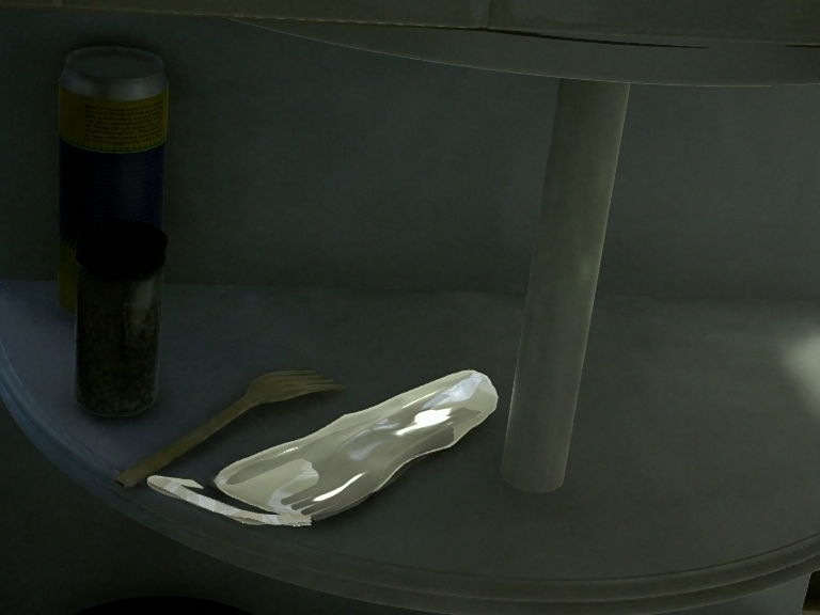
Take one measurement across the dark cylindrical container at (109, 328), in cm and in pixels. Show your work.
Real size ~ 4.2 cm
Edges: (74, 338), (159, 342)
Size in the image = sqrt((159 - 74)**2 + (342 - 338)**2) = 85 px
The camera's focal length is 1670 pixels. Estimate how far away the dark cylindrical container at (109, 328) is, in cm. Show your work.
Depth = focal length * real size / size in the image = 1670 * 4.2 / 85 = 82.5 cm
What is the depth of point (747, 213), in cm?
101.5
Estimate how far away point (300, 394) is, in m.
0.857
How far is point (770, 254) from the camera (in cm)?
103.1
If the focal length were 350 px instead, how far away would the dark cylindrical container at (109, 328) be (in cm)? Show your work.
Depth = focal length * real size / size in the image = 350 * 4.2 / 85 = 17.3 cm
